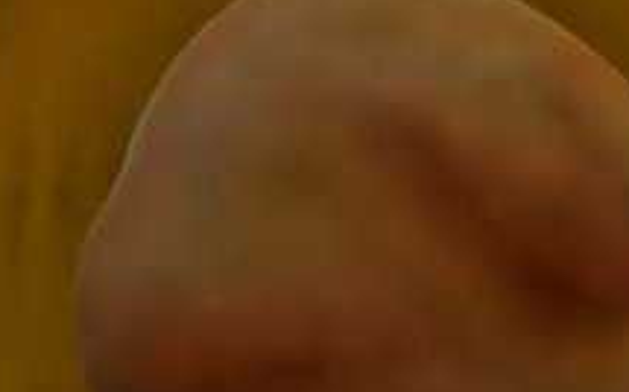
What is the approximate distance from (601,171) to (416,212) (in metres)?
0.017

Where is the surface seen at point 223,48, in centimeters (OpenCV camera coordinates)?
(-0.8, -1.4, 16.4)

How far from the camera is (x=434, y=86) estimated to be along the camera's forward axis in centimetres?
15.8

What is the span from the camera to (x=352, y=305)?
0.518 feet

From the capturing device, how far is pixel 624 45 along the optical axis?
0.207 m

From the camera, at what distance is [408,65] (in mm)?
158

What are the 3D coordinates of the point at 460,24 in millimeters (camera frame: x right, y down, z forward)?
(13, -16, 163)

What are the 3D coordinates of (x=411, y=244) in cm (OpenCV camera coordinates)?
(0.9, 0.4, 15.8)

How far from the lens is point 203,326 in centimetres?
16.1

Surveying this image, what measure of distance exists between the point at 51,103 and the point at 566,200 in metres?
0.077

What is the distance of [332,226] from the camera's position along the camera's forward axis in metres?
0.158

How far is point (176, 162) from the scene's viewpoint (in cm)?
16.3

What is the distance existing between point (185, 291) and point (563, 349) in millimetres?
34

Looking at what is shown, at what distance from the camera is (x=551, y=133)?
0.516ft

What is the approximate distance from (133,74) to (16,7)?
16 mm

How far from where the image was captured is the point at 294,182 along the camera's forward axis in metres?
0.158
